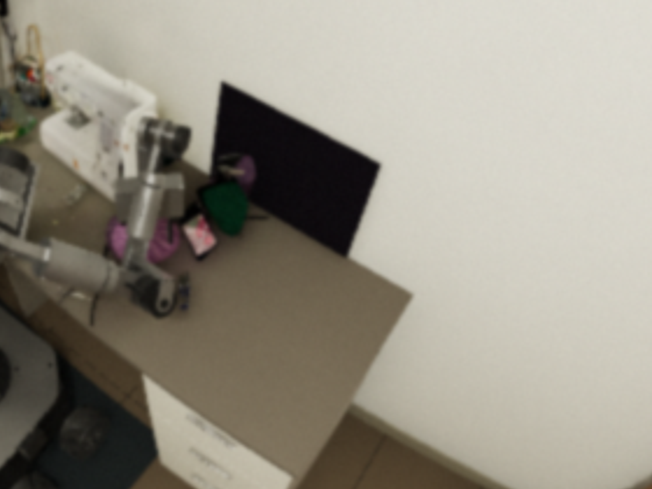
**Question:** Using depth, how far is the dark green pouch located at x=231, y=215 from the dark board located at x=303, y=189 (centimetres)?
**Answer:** 19

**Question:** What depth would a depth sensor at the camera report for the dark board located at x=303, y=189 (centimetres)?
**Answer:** 138

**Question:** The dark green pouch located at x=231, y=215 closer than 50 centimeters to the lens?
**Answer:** no

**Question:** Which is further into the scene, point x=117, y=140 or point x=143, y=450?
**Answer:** point x=143, y=450

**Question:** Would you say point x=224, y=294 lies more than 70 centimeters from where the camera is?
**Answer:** yes

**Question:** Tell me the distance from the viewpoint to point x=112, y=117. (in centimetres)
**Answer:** 122

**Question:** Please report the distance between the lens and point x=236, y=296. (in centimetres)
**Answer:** 129

